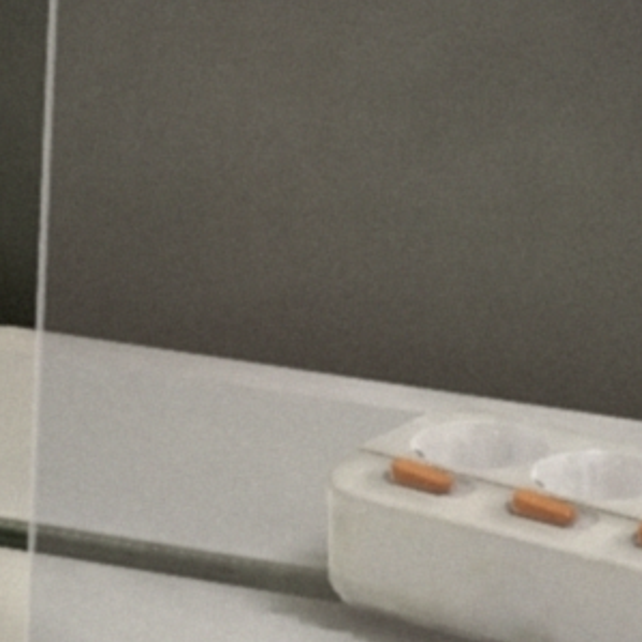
Between point 22,602 and point 11,271, the one that lies farther from the camera is point 11,271.
The z-distance from the camera to point 5,576 is 1.44 m.
The distance of point 24,290 from point 5,576 is about 0.23 m.
The camera is separated from point 9,342 by 1.61 m.
The distance from the camera to point 24,290 comes out to 1.65 m.
Point 5,378 has a depth from the camera of 1.58 m.
